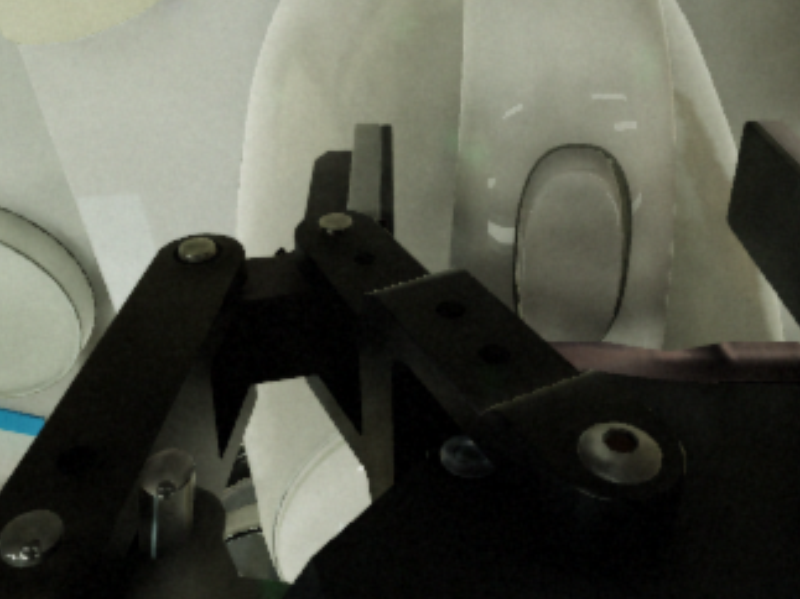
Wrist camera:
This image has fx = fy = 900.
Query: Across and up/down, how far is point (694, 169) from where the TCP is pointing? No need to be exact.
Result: right by 4 cm, down by 1 cm
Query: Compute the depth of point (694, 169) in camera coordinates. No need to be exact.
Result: 20 cm
